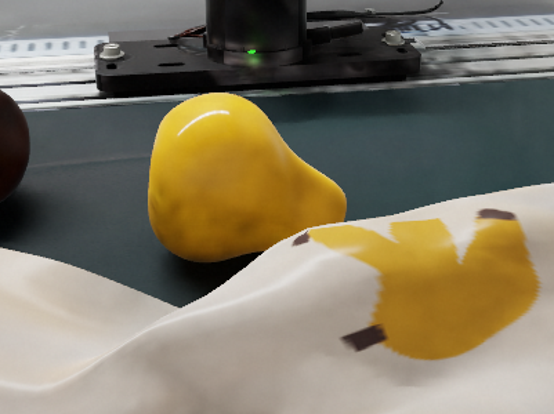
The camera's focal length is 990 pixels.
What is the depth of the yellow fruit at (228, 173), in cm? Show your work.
Physical size ≈ 6.0 cm
Endpoints: (147, 204), (292, 150)
Size in pixels = √((292 − 147)² + (204 − 150)²) = 155 px
Depth = focal length × physical size ÷ size in pixels = 990 × 6.0 ÷ 155 = 38.3 cm
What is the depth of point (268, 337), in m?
0.199
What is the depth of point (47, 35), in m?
0.682
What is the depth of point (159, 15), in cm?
73.2
